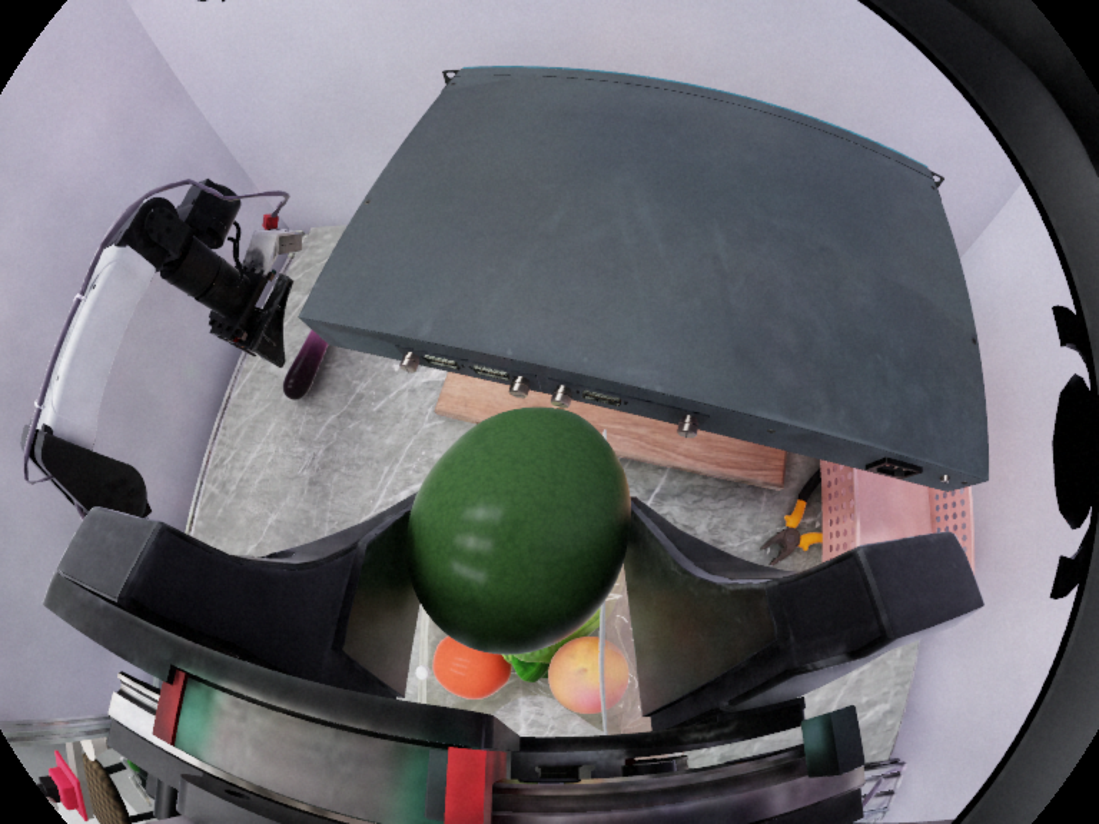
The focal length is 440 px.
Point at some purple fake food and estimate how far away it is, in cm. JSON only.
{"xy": [312, 356], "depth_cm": 57.8}
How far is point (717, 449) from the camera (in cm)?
48.3
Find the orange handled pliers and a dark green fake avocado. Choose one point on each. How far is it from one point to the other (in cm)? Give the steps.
Orange handled pliers: pixel (786, 540), depth ≈ 44.1 cm
Dark green fake avocado: pixel (547, 477), depth ≈ 10.8 cm
Offset across the image ≈ 30.5 cm
Depth offset = 44.1 - 10.8 = 33.3 cm
Distance = √(offset across the image² + depth offset²) = √(30.5² + 33.3²) = 45.2 cm
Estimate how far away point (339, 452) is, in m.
0.56
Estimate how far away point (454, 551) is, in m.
0.10
